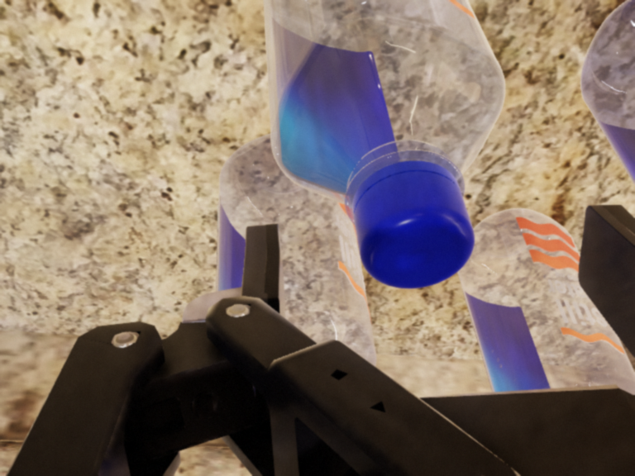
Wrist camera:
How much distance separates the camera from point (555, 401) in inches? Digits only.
3.9
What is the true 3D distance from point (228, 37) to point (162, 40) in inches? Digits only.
1.2
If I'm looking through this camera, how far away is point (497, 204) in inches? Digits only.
16.5
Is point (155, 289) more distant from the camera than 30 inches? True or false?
False
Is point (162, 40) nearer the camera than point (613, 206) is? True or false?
False
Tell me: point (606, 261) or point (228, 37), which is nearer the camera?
point (606, 261)
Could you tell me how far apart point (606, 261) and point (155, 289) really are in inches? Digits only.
13.6
